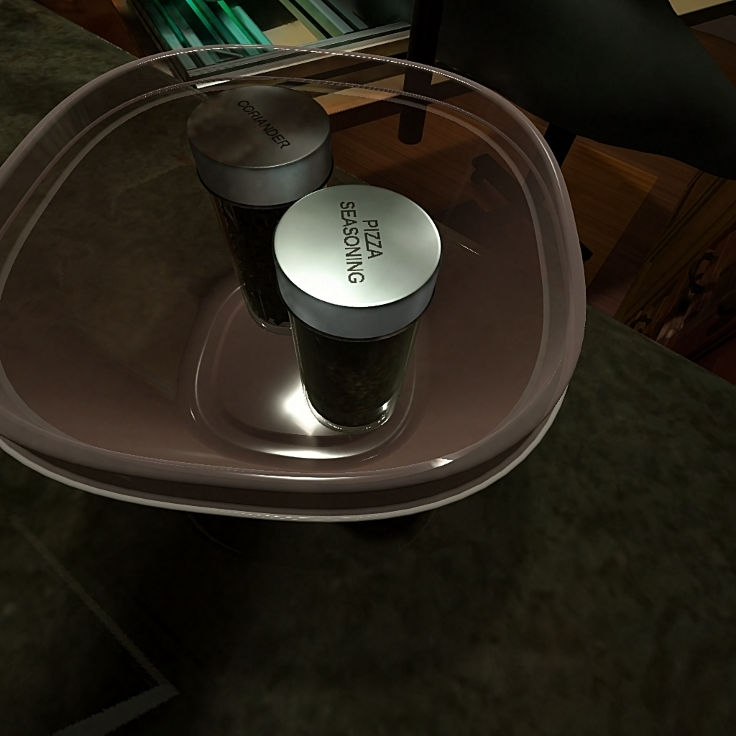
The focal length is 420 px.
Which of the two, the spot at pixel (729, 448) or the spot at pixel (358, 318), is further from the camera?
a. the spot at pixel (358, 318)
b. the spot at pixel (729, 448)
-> b. the spot at pixel (729, 448)
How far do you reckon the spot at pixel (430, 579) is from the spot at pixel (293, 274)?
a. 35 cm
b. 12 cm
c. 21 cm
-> b. 12 cm
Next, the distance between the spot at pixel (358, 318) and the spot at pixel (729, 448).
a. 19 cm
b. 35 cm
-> a. 19 cm
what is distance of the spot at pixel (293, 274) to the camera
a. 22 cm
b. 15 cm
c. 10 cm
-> c. 10 cm
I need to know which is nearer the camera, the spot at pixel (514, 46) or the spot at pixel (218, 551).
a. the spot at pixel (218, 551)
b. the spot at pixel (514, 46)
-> a. the spot at pixel (218, 551)
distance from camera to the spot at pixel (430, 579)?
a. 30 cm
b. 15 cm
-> b. 15 cm
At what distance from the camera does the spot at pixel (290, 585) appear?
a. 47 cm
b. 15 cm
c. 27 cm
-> b. 15 cm
